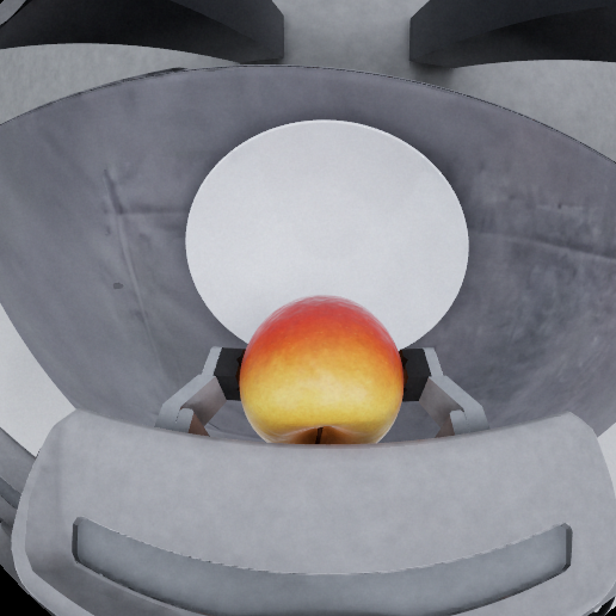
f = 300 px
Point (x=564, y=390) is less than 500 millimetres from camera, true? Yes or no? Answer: Yes.
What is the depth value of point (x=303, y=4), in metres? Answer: 0.514
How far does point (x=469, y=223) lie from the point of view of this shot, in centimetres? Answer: 15.9
